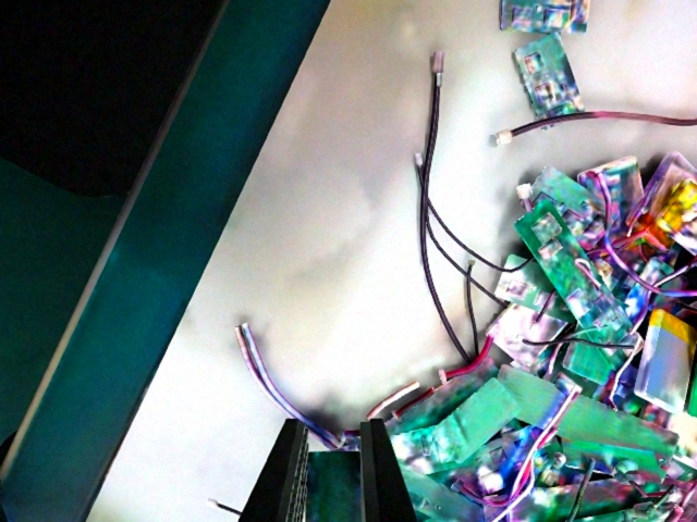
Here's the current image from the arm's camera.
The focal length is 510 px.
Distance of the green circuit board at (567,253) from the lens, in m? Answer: 0.184
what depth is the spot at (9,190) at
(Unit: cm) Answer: 87.2
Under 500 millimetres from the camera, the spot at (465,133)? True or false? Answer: true
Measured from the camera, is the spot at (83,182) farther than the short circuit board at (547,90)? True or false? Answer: true
